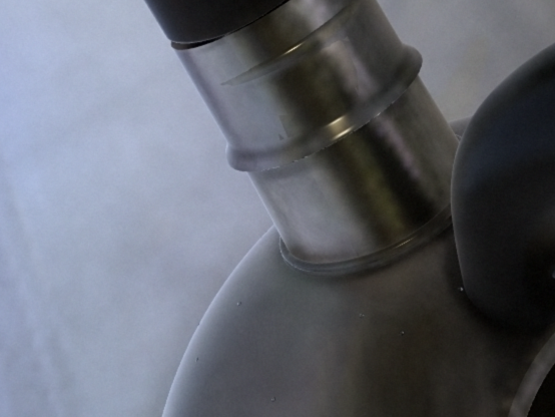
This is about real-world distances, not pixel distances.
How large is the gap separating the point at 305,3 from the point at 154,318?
14.9 cm

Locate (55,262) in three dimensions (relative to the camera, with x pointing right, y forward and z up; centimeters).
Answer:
(-6.6, 28.5, -1.6)

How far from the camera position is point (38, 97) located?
30.2 centimetres

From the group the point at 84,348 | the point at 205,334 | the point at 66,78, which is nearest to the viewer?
the point at 205,334

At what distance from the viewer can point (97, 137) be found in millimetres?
299

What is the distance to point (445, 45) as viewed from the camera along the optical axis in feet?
1.042

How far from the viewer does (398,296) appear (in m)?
0.165

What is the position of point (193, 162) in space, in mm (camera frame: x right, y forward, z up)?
(-26, 298, 14)

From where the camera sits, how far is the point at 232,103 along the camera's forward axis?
163 millimetres

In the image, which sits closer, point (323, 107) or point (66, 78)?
point (323, 107)

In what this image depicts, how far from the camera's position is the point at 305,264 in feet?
0.586

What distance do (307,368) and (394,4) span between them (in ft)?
0.608

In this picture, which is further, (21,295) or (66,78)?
(66,78)

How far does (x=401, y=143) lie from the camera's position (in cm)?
16.5

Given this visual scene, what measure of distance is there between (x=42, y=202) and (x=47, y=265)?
0.77 inches

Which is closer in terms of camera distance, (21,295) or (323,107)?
(323,107)

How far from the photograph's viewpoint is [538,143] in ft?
0.365

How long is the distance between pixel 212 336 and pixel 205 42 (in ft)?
0.192

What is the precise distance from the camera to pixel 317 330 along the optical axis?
169 mm

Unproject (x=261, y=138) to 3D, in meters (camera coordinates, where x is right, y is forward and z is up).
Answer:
(-0.003, 0.165, 0.012)

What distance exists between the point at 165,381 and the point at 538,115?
18.8cm

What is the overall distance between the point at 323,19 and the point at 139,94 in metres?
0.157

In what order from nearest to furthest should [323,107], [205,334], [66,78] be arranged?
[323,107]
[205,334]
[66,78]
